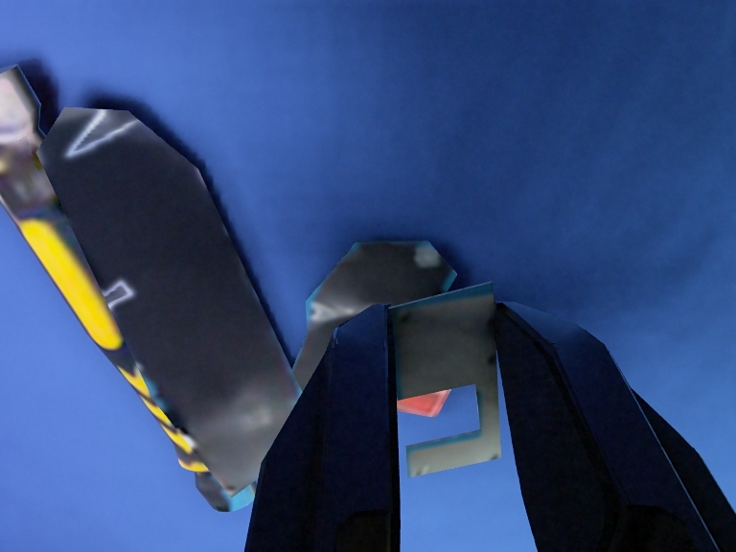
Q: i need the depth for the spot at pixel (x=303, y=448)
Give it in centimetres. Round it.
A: About 7 centimetres.
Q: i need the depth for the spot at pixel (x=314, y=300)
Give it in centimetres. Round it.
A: About 13 centimetres.
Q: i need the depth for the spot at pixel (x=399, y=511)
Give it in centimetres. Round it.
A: About 6 centimetres.
